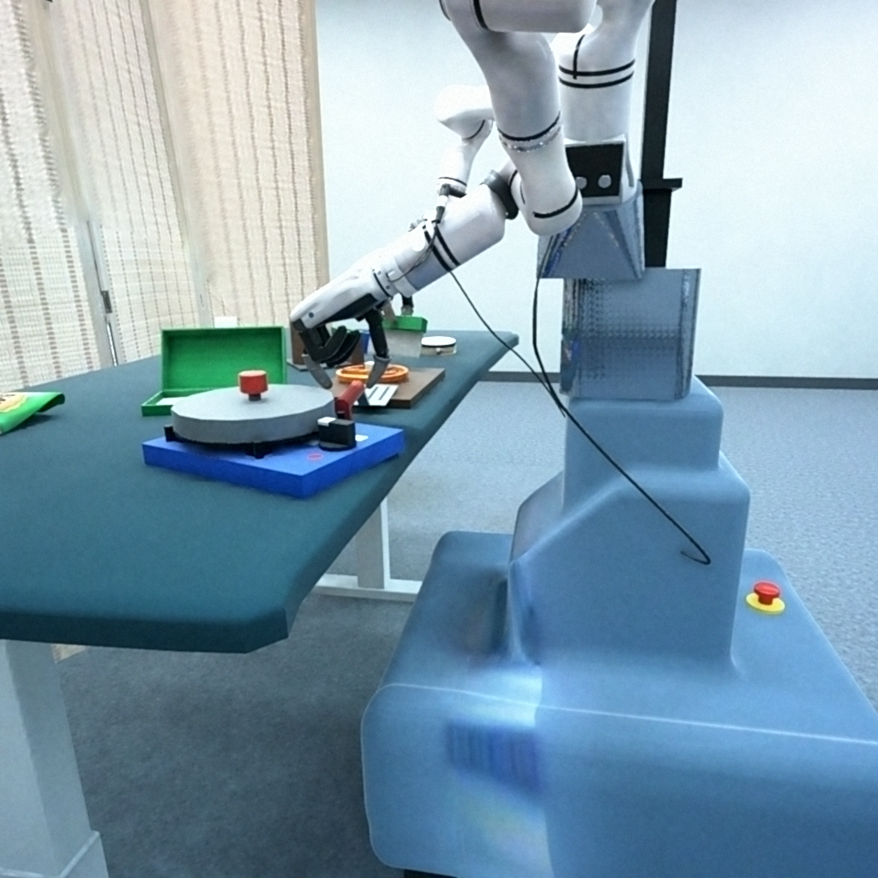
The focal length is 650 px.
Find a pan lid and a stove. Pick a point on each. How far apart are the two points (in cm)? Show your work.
Pan lid: at (215, 419), depth ~ 58.9 cm
Stove: at (336, 439), depth ~ 61.5 cm
Offset in the image plane ~ 10.7 cm
Depth offset = 61.5 - 58.9 = 2.6 cm
Total distance = sqrt(offset in the image plane**2 + depth offset**2) = sqrt(10.7**2 + 2.6**2) = 11.0 cm
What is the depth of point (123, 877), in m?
1.021
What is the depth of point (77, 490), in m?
0.585
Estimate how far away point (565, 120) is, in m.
0.729
